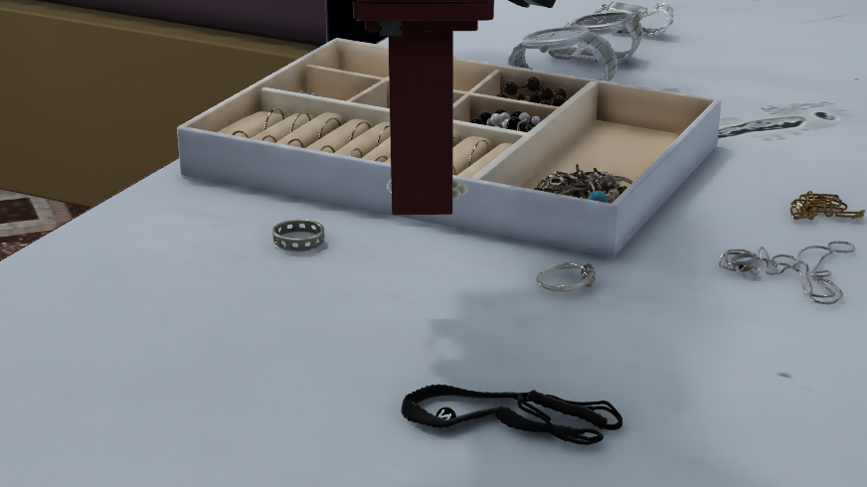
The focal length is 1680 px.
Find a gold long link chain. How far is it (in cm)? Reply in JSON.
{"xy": [833, 198], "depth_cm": 76.1}
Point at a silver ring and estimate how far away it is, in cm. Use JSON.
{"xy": [300, 247], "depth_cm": 70.9}
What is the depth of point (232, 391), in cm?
60.6
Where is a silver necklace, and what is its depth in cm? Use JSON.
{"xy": [747, 253], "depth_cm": 71.1}
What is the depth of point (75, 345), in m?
0.633
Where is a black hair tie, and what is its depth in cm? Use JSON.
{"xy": [515, 421], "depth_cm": 58.5}
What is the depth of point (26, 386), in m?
0.605
